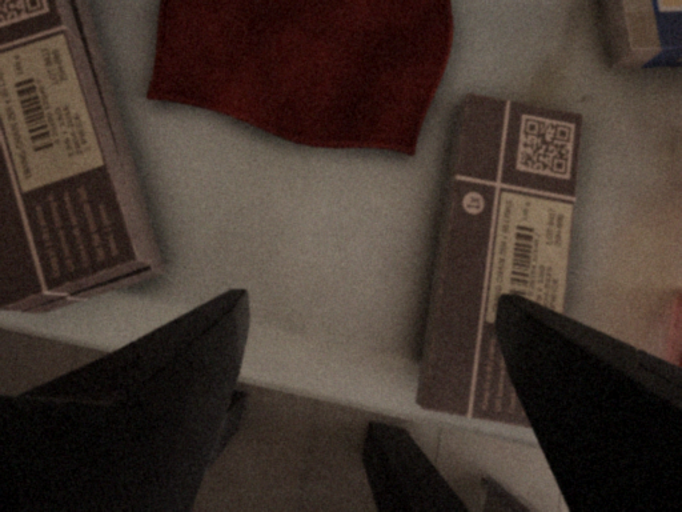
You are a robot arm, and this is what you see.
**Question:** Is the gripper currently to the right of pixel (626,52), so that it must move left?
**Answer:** no

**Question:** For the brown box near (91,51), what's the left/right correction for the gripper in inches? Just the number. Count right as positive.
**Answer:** -4.2

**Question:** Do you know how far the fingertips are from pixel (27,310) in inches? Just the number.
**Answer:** 5.1

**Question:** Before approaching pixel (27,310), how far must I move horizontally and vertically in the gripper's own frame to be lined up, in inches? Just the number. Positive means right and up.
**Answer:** (-4.8, -0.9)

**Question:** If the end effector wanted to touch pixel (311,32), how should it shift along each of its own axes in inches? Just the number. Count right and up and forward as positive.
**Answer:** (-0.9, 2.8, 4.3)

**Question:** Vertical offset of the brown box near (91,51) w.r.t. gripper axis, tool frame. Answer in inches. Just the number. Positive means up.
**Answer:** 2.5

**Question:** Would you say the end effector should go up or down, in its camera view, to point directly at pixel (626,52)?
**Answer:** up

